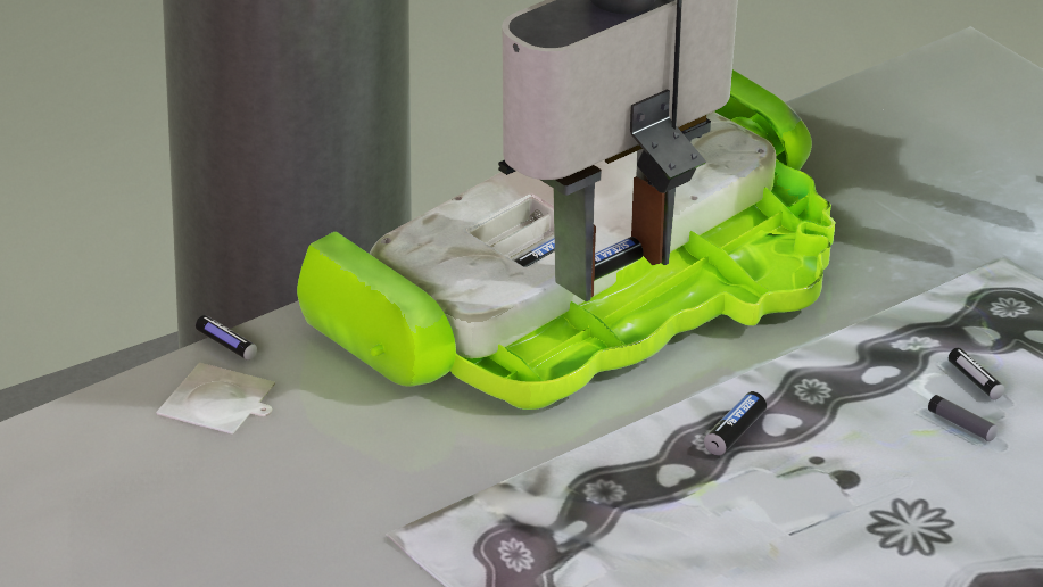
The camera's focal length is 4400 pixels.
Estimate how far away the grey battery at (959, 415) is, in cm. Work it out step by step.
True size ≈ 4.4 cm
Endpoints: (929, 400), (996, 435)
Apparent size = √((996 − 929)² + (435 − 400)²) = 76 px
Depth = focal length × true size / apparent size = 4400 × 4.4 / 76 = 254.7 cm
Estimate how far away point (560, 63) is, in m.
2.35
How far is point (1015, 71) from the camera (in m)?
2.80
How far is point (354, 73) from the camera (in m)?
2.75
